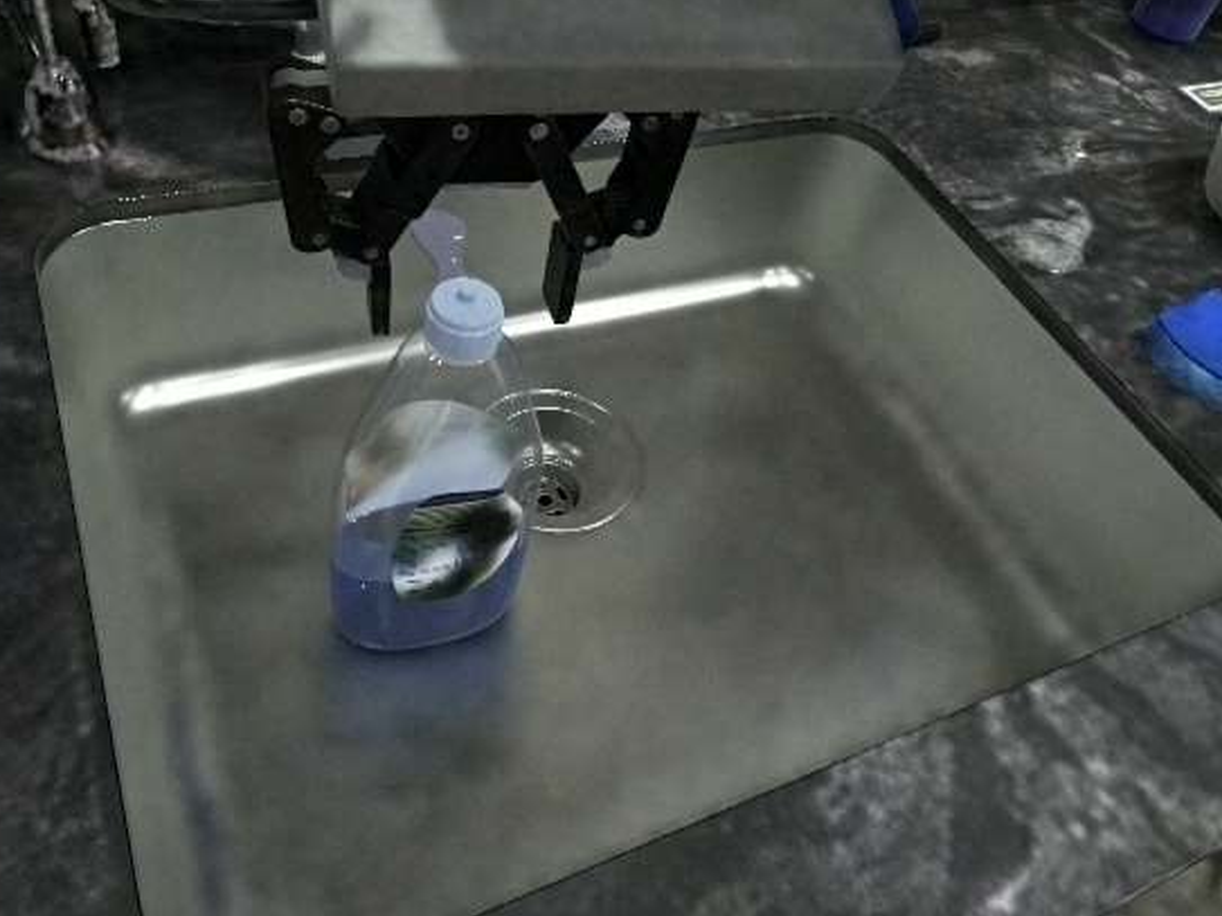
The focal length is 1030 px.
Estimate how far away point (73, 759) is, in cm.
35.2
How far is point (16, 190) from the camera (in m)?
0.526
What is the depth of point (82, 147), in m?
0.543
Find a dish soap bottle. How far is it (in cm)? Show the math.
Location: (419, 577)
Opposite edges: (333, 482), (537, 497)
Size in pixels = sqrt((537 - 333)^2 + (497 - 482)^2) = 205 px
Real size ≈ 9.8 cm
Depth = focal length * real size / size in pixels = 1030 * 9.8 / 205 = 49.2 cm
